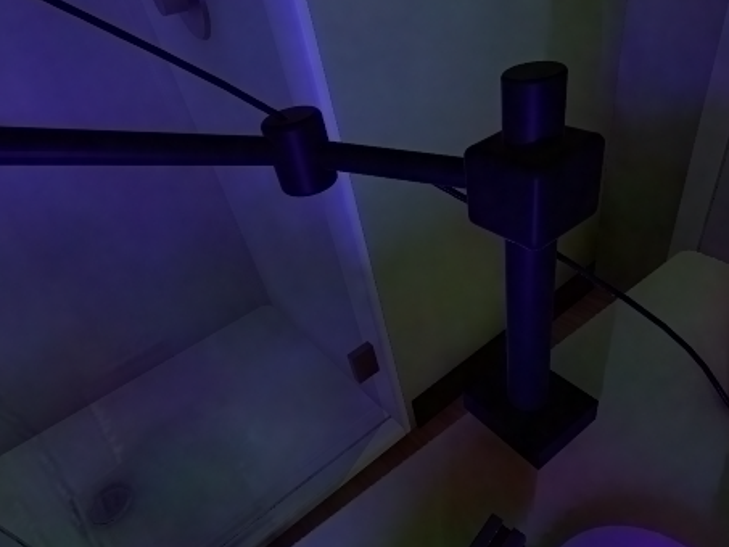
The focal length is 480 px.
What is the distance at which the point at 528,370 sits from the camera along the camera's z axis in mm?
344

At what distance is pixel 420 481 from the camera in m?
0.37

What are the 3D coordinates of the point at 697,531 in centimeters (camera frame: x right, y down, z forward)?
(22.5, 17.4, 29.9)

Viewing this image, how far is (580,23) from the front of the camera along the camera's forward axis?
1053 millimetres

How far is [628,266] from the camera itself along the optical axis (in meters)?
1.44

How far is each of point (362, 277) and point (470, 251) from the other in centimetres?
30.8

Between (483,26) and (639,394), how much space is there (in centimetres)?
75.5

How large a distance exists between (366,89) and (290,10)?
0.16 metres

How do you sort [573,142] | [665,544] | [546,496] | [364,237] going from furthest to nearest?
1. [364,237]
2. [546,496]
3. [665,544]
4. [573,142]

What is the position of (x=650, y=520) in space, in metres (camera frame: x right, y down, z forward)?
(0.199, 0.171, 0.311)

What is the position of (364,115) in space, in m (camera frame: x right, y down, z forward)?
(0.003, -0.264, 0.827)

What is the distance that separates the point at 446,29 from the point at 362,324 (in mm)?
614

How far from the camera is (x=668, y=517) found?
0.31m

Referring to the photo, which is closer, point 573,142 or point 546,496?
point 573,142

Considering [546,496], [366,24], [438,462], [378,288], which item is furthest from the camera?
[378,288]

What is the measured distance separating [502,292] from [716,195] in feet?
1.81

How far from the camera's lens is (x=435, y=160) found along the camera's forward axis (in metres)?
0.29

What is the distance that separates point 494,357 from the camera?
139.4 centimetres

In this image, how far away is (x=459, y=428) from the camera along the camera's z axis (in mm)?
399

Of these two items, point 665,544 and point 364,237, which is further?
point 364,237

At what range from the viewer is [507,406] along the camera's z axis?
0.38m

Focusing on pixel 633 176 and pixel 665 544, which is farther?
pixel 633 176

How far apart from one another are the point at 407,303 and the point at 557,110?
0.85 metres
